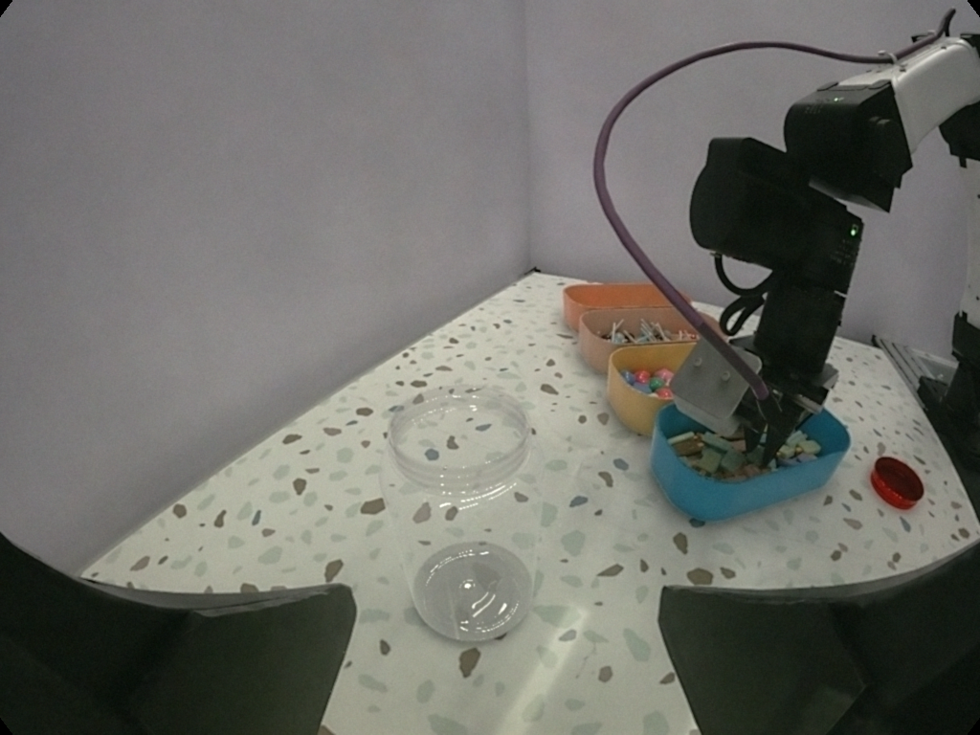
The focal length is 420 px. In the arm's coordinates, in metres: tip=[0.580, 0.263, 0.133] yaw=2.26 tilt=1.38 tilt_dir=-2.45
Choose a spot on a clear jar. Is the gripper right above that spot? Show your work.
Clear jar: pixel (455, 528)
Spot straight below the gripper: (503, 709)
Offset right in the image ~ -0.017 m
Offset up in the image ~ 0.039 m
Image right, in the arm's axes = (cos(yaw), sin(yaw)) = (cos(2.26), sin(2.26)) = (-0.636, 0.772)
Image up, in the arm's axes = (-sin(yaw), cos(yaw)) = (-0.772, -0.636)
Move = offset right * image right + offset up * image up = -0.017 * (-0.636, 0.772) + 0.039 * (-0.772, -0.636) = (-0.019, -0.038) m
New position = tip + move = (0.580, 0.263) + (-0.019, -0.038) = (0.561, 0.225) m
Distance to move = sqrt((-0.019)**2 + (-0.038)**2) = 0.042 m
Lined up (within 0.02 m)? 0.042 >= 0.02, so no
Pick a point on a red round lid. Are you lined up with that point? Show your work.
Red round lid: pixel (906, 483)
Spot straight below the gripper: (503, 709)
Offset right in the image ~ 0.401 m
Offset up in the image ~ 0.103 m
Image right, in the arm's axes = (cos(yaw), sin(yaw)) = (cos(2.26), sin(2.26)) = (-0.636, 0.772)
Image up, in the arm's axes = (-sin(yaw), cos(yaw)) = (-0.772, -0.636)
Move = offset right * image right + offset up * image up = 0.401 * (-0.636, 0.772) + 0.103 * (-0.772, -0.636) = (-0.335, 0.244) m
New position = tip + move = (0.580, 0.263) + (-0.335, 0.244) = (0.245, 0.507) m
Distance to move = sqrt((-0.335)**2 + 0.244**2) = 0.414 m
Lined up (within 0.02 m)? 0.414 >= 0.02, so no
